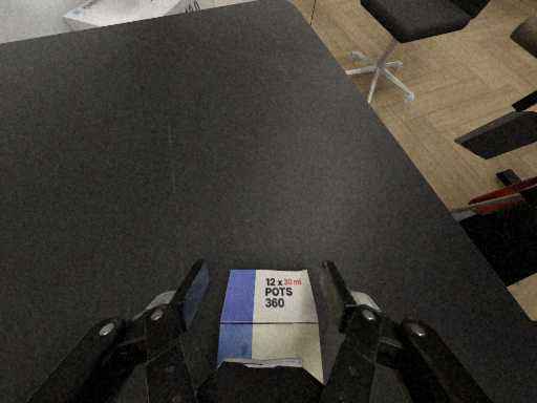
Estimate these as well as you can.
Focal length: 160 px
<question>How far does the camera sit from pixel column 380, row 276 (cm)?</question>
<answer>16.8cm</answer>
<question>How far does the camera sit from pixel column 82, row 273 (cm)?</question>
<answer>16.6cm</answer>
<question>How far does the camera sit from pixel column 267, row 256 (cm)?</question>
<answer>17.3cm</answer>
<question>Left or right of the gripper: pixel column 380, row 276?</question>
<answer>Right</answer>
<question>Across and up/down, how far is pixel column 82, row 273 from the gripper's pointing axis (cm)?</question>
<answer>18.8cm left; 3.5cm down</answer>
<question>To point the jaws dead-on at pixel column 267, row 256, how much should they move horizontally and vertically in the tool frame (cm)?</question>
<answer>0.2cm right; 2.4cm down</answer>
